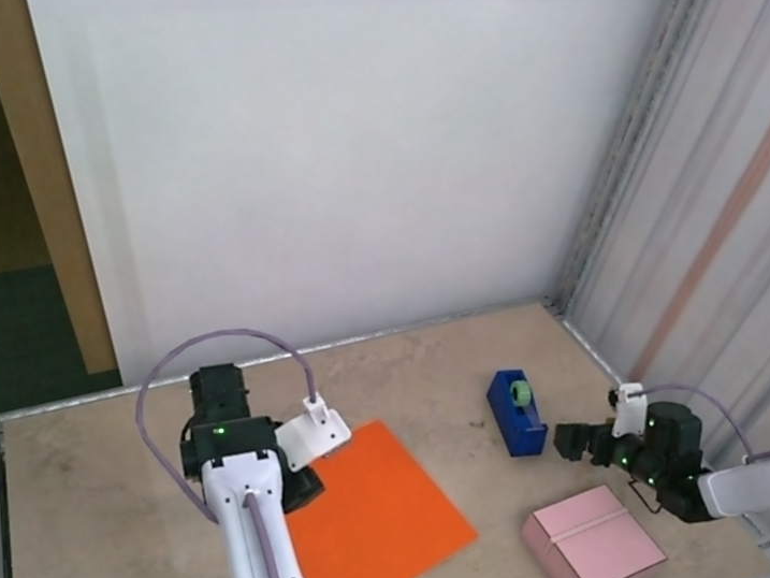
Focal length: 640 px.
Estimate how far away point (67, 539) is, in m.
0.956
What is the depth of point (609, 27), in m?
1.054
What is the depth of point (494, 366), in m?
1.278
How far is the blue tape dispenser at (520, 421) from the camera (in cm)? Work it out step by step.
Actual size ~ 16.3 cm
Opposite edges: (500, 370), (534, 455)
Size in pixels = sqrt((534 - 500)**2 + (455 - 370)**2) = 92 px
Depth = focal length * actual size / size in pixels = 640 * 16.3 / 92 = 113.4 cm
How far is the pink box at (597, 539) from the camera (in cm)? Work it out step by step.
Actual size ~ 15.7 cm
Opposite edges: (547, 575), (632, 516)
Size in pixels = sqrt((632 - 547)**2 + (575 - 516)**2) = 103 px
Depth = focal length * actual size / size in pixels = 640 * 15.7 / 103 = 97.6 cm
